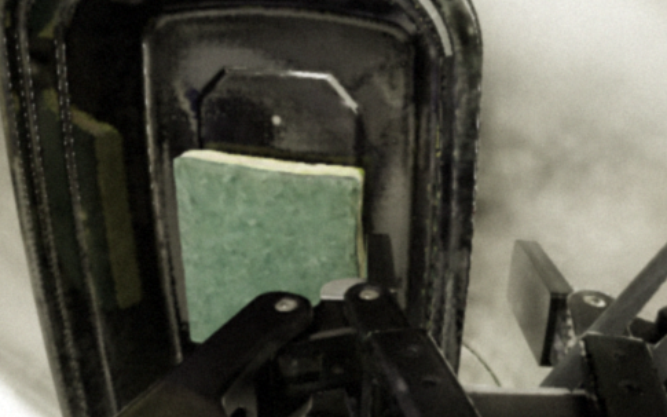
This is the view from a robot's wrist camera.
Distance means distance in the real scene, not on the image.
The straight-line distance between the spot at x=294, y=110 and the spot at x=332, y=75 is 2 cm.
Along the camera's viewing axis, the spot at x=79, y=377 is 22 cm out.
The image puts the spot at x=332, y=75 at a depth of 20 cm.
From the viewpoint of this photo, the spot at x=294, y=110 is 21 cm away.
